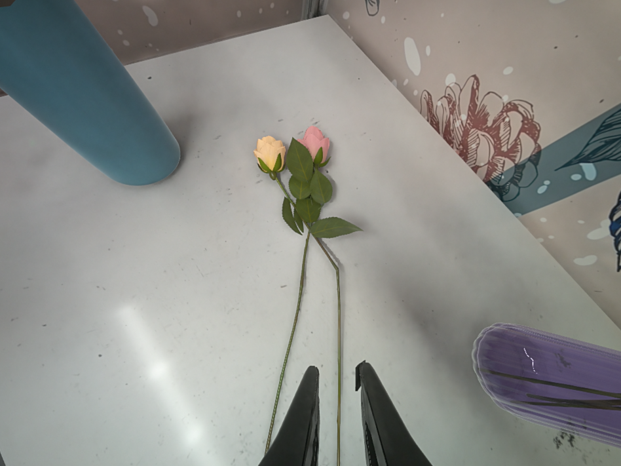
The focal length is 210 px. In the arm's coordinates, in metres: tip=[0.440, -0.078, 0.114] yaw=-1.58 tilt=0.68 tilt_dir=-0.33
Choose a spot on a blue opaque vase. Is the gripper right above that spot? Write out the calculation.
Blue opaque vase: at (57, 79)
Where the gripper would land: (297, 326)
Error right in the picture ≈ -0.195 m
Error up in the picture ≈ 0.188 m
Picture right, in the arm's axes = (cos(yaw), sin(yaw)) = (cos(-1.58), sin(-1.58)) = (-0.009, -1.000)
Picture up, in the arm's axes = (-sin(yaw), cos(yaw)) = (1.000, -0.009)
Move = error right × picture right + error up × picture up = -0.195 × (-0.009, -1.000) + 0.188 × (1.000, -0.009) = (0.190, 0.193) m
Goal = tip + move = (0.440, -0.078) + (0.190, 0.193) = (0.630, 0.115) m
Distance to move = √(0.190² + 0.193²) = 0.271 m
Lined up (within 0.02 m)? 0.271 ≥ 0.02, so no
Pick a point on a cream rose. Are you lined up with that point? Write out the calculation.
Cream rose: at (268, 145)
Where the gripper would land: (297, 326)
Error right in the picture ≈ -0.049 m
Error up in the picture ≈ 0.238 m
Picture right, in the arm's axes = (cos(yaw), sin(yaw)) = (cos(-1.58), sin(-1.58)) = (-0.009, -1.000)
Picture up, in the arm's axes = (-sin(yaw), cos(yaw)) = (1.000, -0.009)
Move = error right × picture right + error up × picture up = -0.049 × (-0.009, -1.000) + 0.238 × (1.000, -0.009) = (0.238, 0.047) m
Goal = tip + move = (0.440, -0.078) + (0.238, 0.047) = (0.678, -0.031) m
Distance to move = √(0.238² + 0.047²) = 0.243 m
Lined up (within 0.02 m)? 0.243 ≥ 0.02, so no
